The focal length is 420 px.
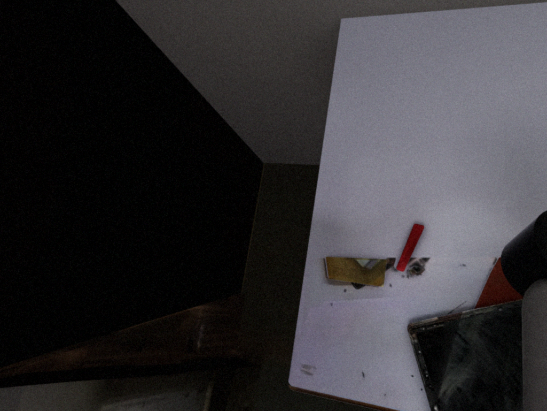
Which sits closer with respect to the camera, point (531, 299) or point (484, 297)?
point (531, 299)

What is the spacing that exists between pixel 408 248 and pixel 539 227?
291 mm

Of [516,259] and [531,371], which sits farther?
[516,259]

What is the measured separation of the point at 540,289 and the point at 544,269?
15mm

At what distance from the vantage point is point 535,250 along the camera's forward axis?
32.0 cm

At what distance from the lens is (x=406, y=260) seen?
23.91 inches

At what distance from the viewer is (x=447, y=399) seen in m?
0.54

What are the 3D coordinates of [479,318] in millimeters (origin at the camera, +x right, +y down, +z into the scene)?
(270, 148, 556)

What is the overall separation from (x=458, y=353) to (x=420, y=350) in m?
0.05

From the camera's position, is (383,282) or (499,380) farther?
(383,282)

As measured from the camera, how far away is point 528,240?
329 mm

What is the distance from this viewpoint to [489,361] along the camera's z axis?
0.54 meters

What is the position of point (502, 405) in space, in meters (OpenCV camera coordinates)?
(0.283, 0.247, 0.522)

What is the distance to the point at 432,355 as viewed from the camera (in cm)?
56.0

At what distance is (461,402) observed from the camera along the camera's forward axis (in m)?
0.54

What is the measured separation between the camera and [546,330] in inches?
11.54

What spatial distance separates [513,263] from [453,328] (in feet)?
0.81
